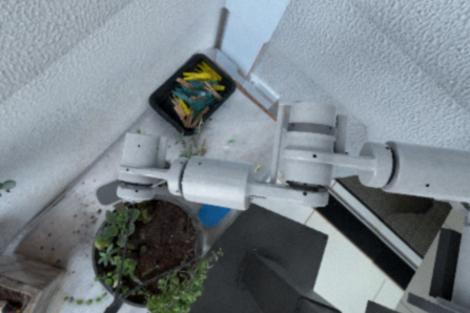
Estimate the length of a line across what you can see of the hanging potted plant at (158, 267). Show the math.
Actual size ≈ 26.4 cm
Opposite edges: (92, 263), (206, 271)
Apparent size = sqrt((206 - 92)^2 + (271 - 263)^2) = 114 px
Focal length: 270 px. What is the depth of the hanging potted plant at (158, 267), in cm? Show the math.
Distance = focal length * actual size / apparent size = 270 * 26.4 / 114 = 62.5 cm
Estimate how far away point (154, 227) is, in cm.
69.0
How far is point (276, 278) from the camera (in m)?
0.925
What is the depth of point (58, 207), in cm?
74.2
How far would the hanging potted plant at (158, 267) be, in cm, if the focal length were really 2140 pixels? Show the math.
Distance = focal length * actual size / apparent size = 2140 * 26.4 / 114 = 495.6 cm
